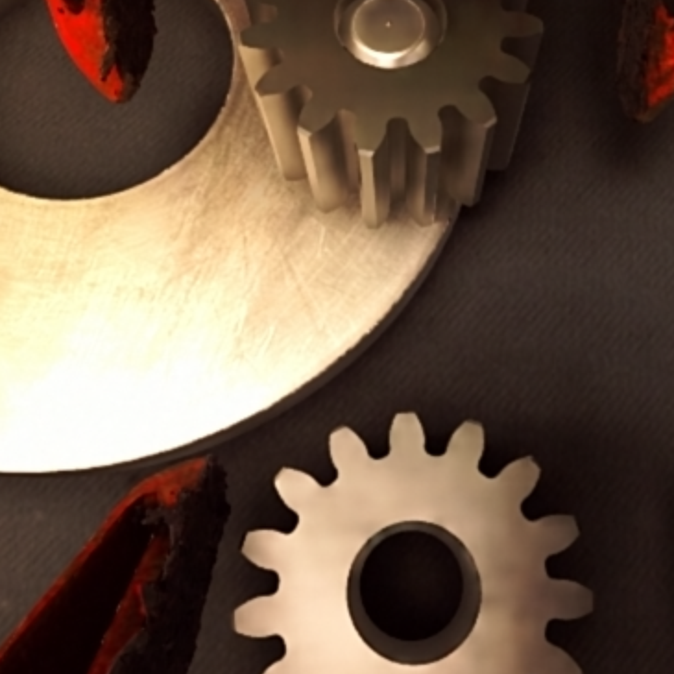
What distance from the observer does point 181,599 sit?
0.256 feet

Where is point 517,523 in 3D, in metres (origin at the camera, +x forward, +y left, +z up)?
(0.094, -0.022, -0.022)

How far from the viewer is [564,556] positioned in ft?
0.387

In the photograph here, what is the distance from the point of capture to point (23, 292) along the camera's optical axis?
0.127 meters

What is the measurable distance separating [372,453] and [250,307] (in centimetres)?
3.0

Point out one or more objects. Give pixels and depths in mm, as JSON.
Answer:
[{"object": "silver planetary gear", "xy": [366, 146], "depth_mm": 102}]

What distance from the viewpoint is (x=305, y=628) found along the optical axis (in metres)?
0.093

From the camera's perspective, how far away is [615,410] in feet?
0.404

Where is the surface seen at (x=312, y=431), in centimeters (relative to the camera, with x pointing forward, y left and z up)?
(12.6, 0.4, -1.5)

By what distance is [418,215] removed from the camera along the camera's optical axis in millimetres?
122

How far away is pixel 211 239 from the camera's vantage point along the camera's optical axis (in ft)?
0.418

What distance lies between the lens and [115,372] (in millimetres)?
123

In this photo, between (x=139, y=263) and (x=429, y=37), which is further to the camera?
(x=139, y=263)

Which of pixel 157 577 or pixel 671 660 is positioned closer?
pixel 157 577

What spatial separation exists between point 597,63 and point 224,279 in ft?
0.260

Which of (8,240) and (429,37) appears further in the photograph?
(8,240)

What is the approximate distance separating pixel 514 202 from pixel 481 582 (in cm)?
6.8

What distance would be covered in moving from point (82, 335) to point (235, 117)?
1.70 inches
